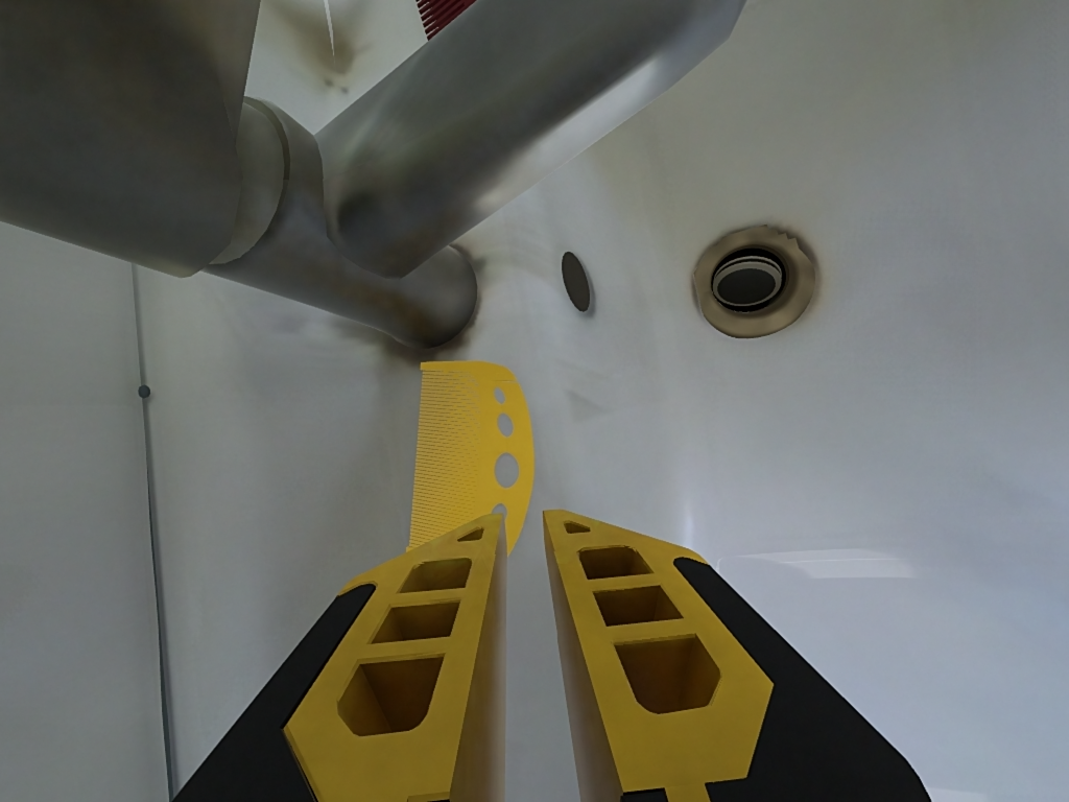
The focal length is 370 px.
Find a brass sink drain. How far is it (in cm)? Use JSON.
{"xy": [757, 324], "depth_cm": 23.1}
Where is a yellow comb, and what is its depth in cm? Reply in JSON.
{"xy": [493, 377], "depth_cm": 15.3}
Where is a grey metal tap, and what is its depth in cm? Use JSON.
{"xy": [291, 238], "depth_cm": 8.5}
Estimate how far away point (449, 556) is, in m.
0.072
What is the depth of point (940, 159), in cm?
19.5
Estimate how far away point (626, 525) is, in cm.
17.6
